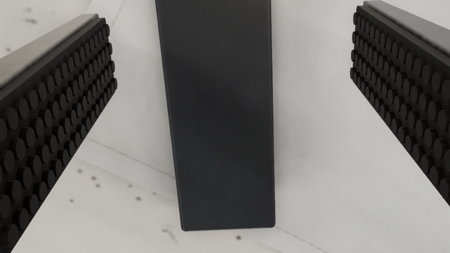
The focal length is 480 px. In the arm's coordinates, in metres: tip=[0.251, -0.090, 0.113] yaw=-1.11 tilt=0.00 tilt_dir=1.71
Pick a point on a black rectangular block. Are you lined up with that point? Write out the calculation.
Black rectangular block: pixel (208, 162)
Where the gripper would land: (231, 32)
Error right in the image: about -0.010 m
Error up in the image: about -0.044 m
Image right, in the arm's axes = (cos(yaw), sin(yaw)) = (cos(-1.11), sin(-1.11)) = (0.445, -0.896)
Image up, in the arm's axes = (-sin(yaw), cos(yaw)) = (0.896, 0.445)
Move = error right * image right + error up * image up = -0.010 * (0.445, -0.896) + (-0.044) * (0.896, 0.445) = (-0.044, -0.011) m
New position = tip + move = (0.251, -0.090) + (-0.044, -0.011) = (0.207, -0.101) m
Distance to move = sqrt((-0.044)^2 + (-0.011)^2) = 0.045 m
Lined up (within 0.02 m)? 0.045 >= 0.02, so no
